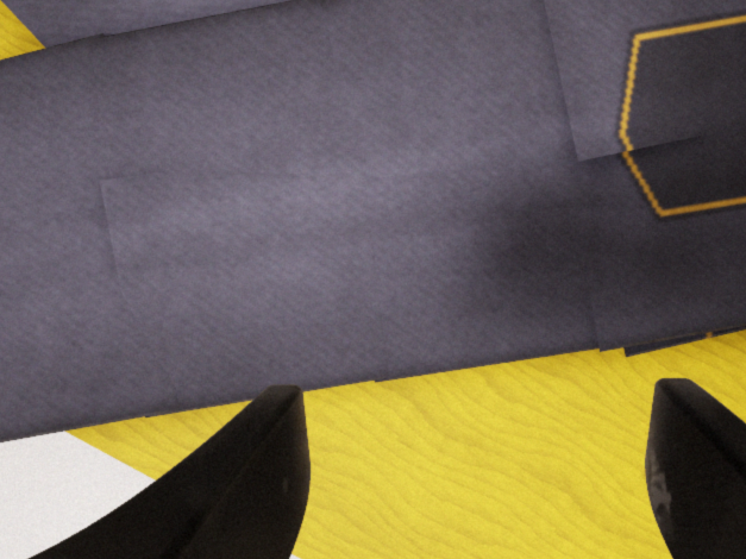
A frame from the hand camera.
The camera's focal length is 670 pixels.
Measured from the fingertips, the surface at (530,397) is twelve centimetres away.
